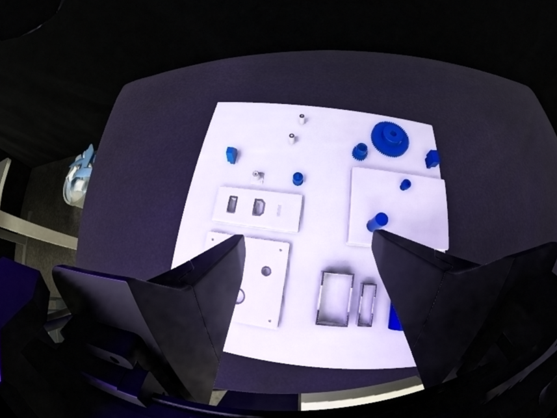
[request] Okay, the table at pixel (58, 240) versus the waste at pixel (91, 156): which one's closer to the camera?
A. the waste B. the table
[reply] A
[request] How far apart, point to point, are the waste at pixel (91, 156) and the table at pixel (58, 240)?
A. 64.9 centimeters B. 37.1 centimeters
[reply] A
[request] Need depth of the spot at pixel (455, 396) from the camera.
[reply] 2.1 centimeters.
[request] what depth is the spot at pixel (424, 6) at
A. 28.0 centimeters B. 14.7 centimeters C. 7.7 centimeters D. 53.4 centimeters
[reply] D
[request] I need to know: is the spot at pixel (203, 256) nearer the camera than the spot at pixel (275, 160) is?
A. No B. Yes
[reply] B
